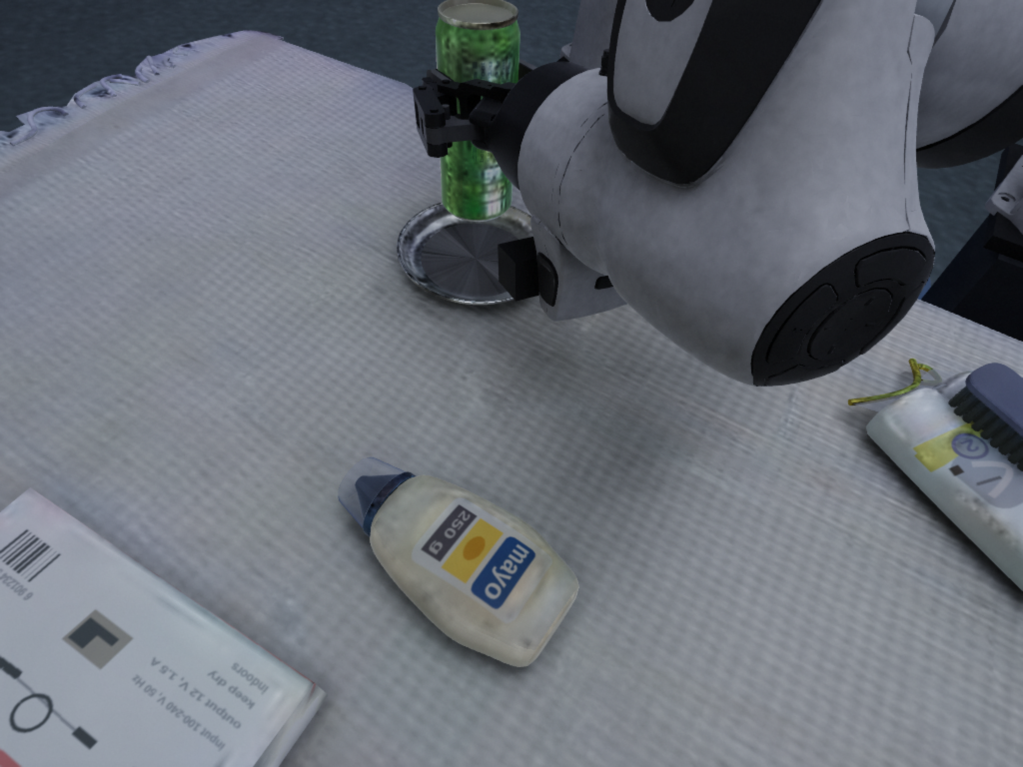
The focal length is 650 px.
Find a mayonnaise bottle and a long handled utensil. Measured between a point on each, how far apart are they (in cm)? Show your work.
Mayonnaise bottle: pixel (476, 576), depth ≈ 35.3 cm
Long handled utensil: pixel (983, 401), depth ≈ 42.1 cm
Difference in the image plane ≈ 33.8 cm
Depth difference = 42.1 - 35.3 = 6.8 cm
Straight-line distance = √(difference in the image plane² + depth difference²) = √(33.8² + 6.8²) = 34.5 cm
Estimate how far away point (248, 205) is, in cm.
59.3
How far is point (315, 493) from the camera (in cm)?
42.3
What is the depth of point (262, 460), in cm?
43.4
